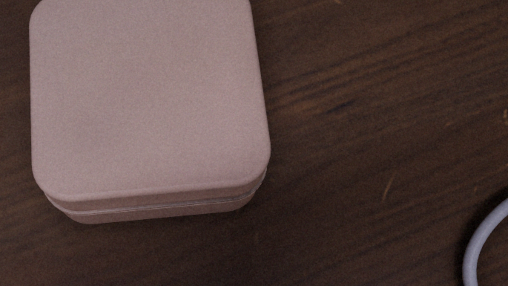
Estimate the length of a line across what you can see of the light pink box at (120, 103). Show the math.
Actual size ~ 9.6 cm
Opposite edges: (30, 111), (263, 91)
Size in the image = sqrt((263 - 30)**2 + (111 - 91)**2) = 234 px
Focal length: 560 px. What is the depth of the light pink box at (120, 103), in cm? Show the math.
Distance = focal length * actual size / size in the image = 560 * 9.6 / 234 = 23.0 cm
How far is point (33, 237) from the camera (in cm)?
26.4
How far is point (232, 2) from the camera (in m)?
0.242
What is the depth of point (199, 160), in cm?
22.3
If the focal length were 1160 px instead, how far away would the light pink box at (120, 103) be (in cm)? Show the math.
Distance = focal length * actual size / size in the image = 1160 * 9.6 / 234 = 47.6 cm
